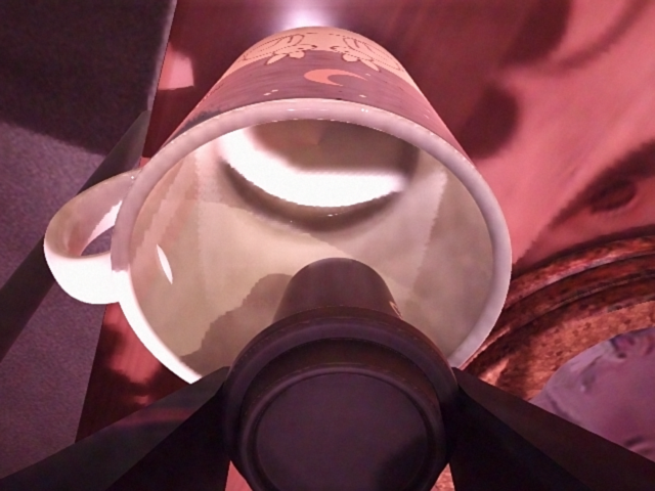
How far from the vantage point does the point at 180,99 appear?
16.8cm

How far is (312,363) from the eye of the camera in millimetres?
68

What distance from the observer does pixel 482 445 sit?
0.07 m

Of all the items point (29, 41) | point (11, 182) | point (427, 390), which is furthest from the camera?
point (11, 182)

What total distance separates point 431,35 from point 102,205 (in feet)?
0.35

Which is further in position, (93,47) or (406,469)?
(93,47)

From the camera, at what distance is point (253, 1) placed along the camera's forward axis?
0.15 meters

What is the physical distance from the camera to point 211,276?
0.14m

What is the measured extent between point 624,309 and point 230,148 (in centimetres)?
14.1

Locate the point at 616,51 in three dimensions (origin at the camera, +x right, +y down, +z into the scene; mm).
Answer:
(88, -59, 160)

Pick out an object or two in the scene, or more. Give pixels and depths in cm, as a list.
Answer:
- brown round trivet (523, 288): 20.1 cm
- small dark container (335, 360): 6.8 cm

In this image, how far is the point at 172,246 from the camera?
130 mm

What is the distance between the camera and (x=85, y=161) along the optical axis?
3.257 feet

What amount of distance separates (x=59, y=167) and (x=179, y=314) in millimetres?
1007

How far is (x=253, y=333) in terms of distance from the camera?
0.14 meters

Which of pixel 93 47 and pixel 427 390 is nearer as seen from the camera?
pixel 427 390

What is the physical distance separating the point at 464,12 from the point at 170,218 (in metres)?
0.10

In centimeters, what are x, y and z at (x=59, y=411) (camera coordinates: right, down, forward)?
(-71.8, 44.6, 141.2)
